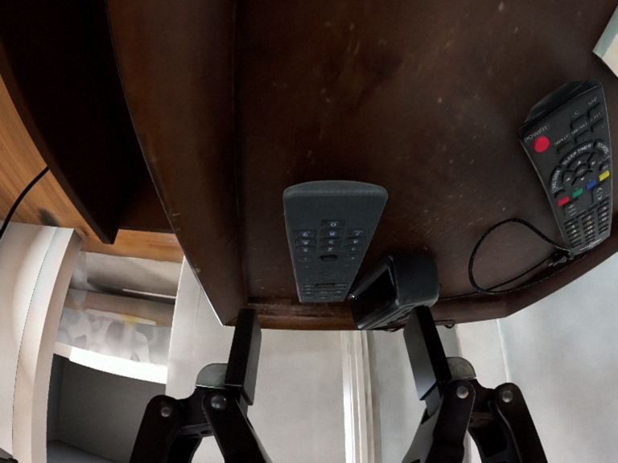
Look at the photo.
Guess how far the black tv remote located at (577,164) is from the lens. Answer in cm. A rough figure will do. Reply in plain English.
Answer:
Relative to the camera, the black tv remote located at (577,164) sits at a depth of 9 cm.
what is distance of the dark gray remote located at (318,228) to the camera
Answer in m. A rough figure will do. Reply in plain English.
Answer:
From the lens, the dark gray remote located at (318,228) is about 0.14 m away.
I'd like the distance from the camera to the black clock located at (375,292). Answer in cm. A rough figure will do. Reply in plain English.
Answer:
The depth of the black clock located at (375,292) is 23 cm.
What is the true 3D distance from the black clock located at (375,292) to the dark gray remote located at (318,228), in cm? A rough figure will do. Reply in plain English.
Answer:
The straight-line distance between the black clock located at (375,292) and the dark gray remote located at (318,228) is 12 cm.
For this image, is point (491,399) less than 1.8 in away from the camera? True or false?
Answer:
false
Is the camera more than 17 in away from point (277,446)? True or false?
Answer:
true
